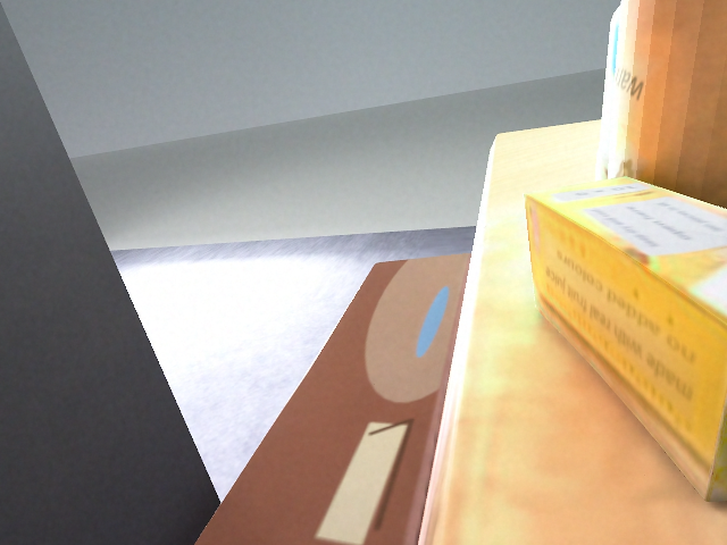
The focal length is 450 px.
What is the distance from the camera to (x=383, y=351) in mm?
304

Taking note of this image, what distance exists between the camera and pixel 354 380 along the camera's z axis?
281mm

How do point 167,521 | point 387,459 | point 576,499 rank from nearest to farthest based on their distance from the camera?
point 576,499 < point 387,459 < point 167,521

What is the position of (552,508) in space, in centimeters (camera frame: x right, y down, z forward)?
(6.4, 7.9, 15.2)

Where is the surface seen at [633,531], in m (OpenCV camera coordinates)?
(0.084, 0.081, 0.140)

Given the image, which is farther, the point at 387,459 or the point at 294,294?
the point at 294,294

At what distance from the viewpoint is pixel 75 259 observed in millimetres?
240

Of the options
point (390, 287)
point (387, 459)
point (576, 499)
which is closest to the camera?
point (576, 499)

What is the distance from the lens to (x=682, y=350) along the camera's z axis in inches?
5.50

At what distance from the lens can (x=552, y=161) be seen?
0.561m

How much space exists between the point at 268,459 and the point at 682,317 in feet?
0.636

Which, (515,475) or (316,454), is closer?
(515,475)

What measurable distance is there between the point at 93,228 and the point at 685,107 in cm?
30.3

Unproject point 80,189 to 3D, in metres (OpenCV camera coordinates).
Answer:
(-0.154, -0.045, 0.245)

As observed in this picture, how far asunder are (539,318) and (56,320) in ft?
0.839

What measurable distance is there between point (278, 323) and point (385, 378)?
3.920 feet

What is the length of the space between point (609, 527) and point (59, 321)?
25.4 cm

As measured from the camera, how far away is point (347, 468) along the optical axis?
21.9 centimetres

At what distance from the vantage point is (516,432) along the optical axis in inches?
7.26

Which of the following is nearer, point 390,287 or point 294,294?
point 390,287

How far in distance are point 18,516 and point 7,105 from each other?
190 millimetres

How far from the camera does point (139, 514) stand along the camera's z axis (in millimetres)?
271

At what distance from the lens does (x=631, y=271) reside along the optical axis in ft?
0.518
